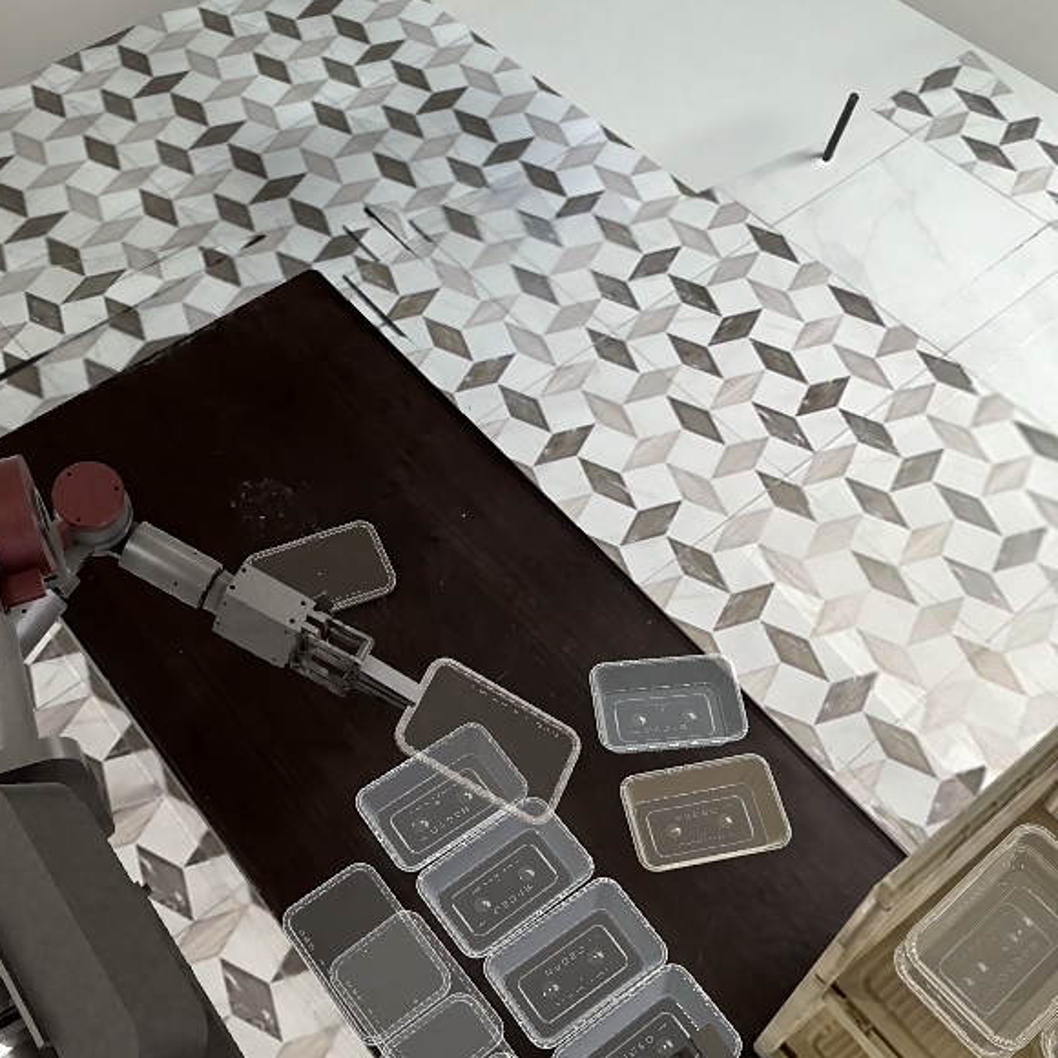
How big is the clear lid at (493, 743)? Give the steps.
True size ≈ 16.8 cm
Edge pixels: (418, 700), (565, 785)
Apparent size = √((565 - 418)² + (785 - 700)²) = 170 px
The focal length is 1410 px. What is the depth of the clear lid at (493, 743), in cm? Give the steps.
Depth = focal length × true size / apparent size = 1410 × 16.8 / 170 = 139.3 cm
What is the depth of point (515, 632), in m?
1.74
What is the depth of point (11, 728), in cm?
92.3
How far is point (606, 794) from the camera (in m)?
1.61
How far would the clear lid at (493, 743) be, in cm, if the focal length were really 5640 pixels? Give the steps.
Depth = focal length × true size / apparent size = 5640 × 16.8 / 170 = 557.4 cm
